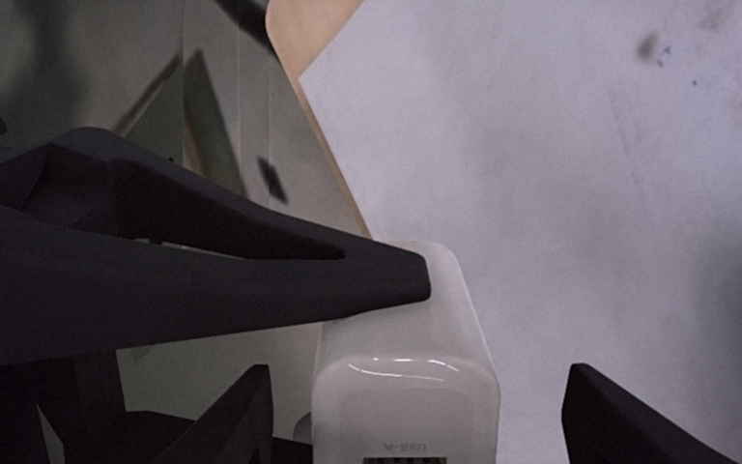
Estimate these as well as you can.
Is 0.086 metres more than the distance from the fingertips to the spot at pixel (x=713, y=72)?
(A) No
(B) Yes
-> (A) No
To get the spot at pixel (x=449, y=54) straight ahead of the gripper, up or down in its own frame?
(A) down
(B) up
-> (B) up
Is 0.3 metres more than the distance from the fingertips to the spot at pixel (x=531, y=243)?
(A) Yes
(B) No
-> (A) Yes
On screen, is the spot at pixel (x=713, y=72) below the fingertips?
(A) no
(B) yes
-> (A) no
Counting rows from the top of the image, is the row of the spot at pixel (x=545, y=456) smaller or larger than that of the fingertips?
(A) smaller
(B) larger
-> (B) larger
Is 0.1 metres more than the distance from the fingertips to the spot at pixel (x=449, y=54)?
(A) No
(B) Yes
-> (A) No
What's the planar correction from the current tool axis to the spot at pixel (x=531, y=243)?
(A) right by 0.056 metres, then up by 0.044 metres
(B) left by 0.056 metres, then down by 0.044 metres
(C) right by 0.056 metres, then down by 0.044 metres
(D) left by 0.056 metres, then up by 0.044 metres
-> (C) right by 0.056 metres, then down by 0.044 metres
